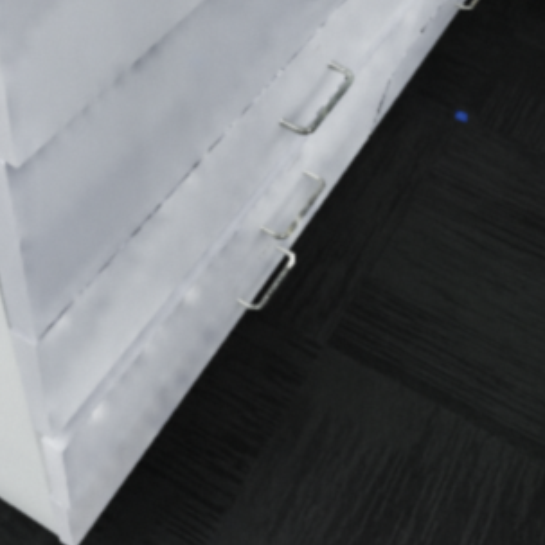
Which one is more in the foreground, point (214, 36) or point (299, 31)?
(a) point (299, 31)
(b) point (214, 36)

b

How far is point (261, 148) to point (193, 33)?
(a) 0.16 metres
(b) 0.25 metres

b

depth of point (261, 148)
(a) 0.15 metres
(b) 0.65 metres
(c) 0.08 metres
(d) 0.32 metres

b

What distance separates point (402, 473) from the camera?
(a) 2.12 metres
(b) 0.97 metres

b

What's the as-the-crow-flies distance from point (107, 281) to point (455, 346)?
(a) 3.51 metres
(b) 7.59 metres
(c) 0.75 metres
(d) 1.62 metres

c

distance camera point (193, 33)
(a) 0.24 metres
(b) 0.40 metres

b

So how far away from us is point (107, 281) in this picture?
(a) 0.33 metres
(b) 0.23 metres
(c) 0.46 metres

c

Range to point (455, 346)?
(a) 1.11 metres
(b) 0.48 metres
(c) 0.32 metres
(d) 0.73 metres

a

